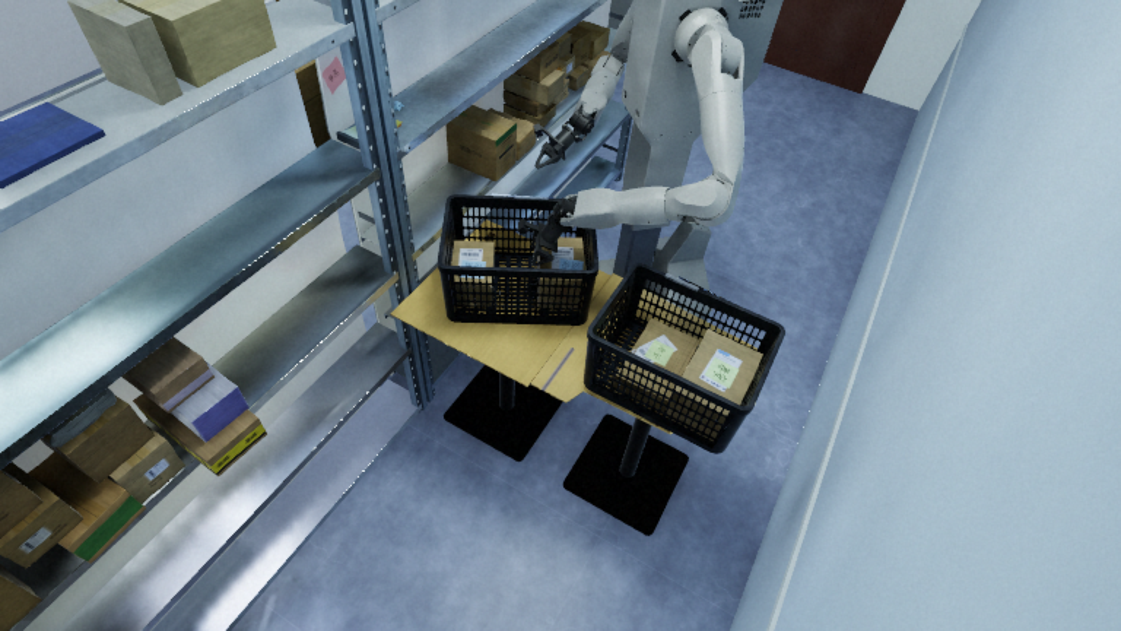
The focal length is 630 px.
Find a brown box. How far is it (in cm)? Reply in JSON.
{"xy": [489, 149], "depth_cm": 223.8}
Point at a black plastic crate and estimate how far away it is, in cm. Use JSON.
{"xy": [637, 272], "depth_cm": 191.0}
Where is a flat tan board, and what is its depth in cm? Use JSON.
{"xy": [517, 351], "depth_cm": 198.6}
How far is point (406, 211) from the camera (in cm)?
192.9
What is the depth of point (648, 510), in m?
2.448
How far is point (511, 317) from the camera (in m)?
2.042
